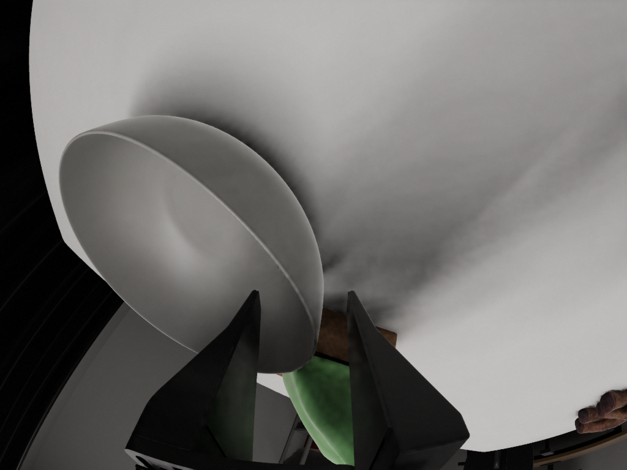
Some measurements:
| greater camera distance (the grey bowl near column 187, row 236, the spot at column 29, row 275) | the spot at column 29, row 275 |
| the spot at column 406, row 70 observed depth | 9.1 cm |
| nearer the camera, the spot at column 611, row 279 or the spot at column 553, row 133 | the spot at column 553, row 133 |
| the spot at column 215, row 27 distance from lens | 9.7 cm |
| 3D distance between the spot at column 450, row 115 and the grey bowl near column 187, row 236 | 19.1 cm |
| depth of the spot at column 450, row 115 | 9.6 cm |
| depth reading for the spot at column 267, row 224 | 8.2 cm |
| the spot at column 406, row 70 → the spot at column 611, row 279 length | 20.0 cm |
